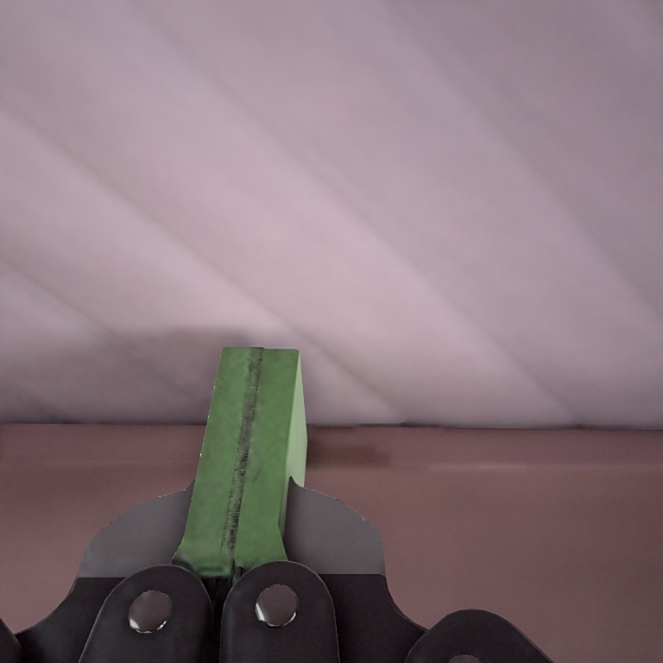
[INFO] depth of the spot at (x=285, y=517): 7.5 centimeters
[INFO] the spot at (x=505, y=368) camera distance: 10.8 centimeters
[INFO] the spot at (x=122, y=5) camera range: 7.6 centimeters
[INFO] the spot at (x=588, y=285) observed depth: 9.8 centimeters
